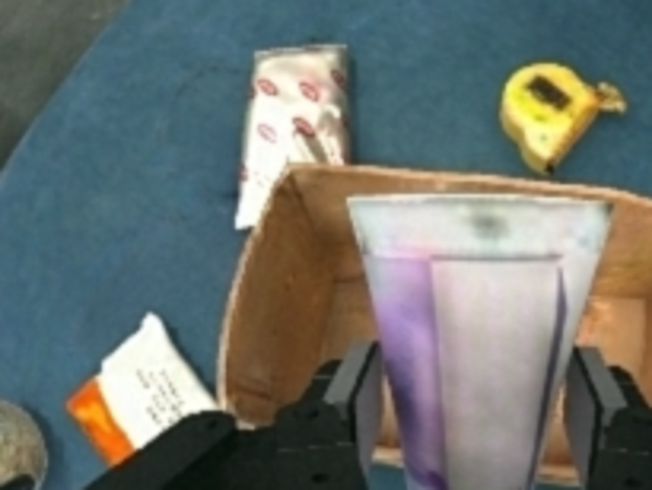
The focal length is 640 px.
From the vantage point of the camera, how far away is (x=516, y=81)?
44.6cm

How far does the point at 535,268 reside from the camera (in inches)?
4.96

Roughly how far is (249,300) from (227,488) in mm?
208

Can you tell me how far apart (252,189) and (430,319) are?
348mm

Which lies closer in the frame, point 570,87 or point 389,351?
point 389,351

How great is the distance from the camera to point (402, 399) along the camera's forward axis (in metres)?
0.152

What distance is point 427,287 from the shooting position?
0.439ft

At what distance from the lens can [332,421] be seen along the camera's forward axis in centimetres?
11.0

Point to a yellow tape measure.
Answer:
(545, 93)

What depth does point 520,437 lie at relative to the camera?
5.71 inches

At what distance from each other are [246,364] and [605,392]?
226mm

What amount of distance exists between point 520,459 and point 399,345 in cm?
4.5

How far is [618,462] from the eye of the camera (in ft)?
0.260

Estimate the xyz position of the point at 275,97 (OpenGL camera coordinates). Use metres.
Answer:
(-0.042, 0.113, -0.482)

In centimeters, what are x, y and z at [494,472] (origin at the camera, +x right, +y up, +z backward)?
(4.2, -5.8, -15.0)

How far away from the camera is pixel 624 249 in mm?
325

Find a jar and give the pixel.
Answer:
(20, 456)
